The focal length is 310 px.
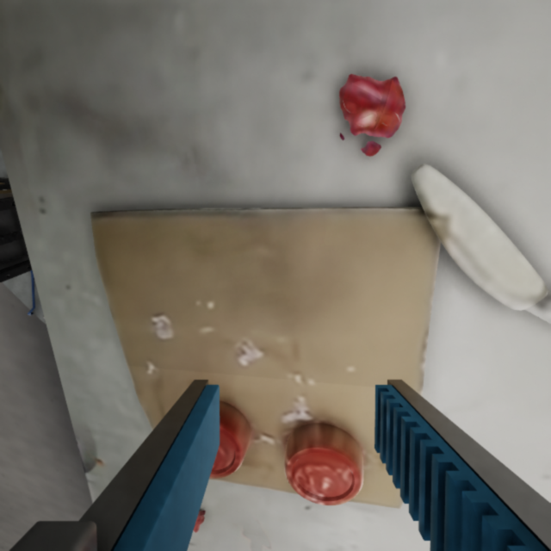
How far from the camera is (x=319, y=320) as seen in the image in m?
0.137

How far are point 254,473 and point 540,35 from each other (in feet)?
0.749

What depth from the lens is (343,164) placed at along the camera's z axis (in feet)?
0.376

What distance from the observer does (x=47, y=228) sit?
0.507 ft

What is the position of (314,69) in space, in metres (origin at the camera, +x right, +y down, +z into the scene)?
(0.013, -0.069, 0.105)

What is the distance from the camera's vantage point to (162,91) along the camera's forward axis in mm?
119

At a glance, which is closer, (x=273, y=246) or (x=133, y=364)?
(x=273, y=246)

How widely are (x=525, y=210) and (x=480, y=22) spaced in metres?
0.060

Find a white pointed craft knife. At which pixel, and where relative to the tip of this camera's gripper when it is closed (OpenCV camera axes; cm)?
[450,210], offset (5.2, -5.6, 2.4)

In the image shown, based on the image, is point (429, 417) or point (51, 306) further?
point (51, 306)

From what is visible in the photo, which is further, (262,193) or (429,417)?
(262,193)

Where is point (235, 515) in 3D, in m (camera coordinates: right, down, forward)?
(-0.027, 0.163, 0.213)

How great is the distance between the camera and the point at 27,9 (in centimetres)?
11.8

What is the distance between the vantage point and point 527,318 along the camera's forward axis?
0.122 m

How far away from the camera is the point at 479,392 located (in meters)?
0.138

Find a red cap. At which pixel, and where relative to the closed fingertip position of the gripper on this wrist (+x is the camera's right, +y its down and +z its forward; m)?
(313,469), offset (0.013, 0.061, 0.076)

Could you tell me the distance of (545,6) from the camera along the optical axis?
0.289 ft

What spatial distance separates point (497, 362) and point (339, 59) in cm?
13.2

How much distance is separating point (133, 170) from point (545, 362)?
188mm
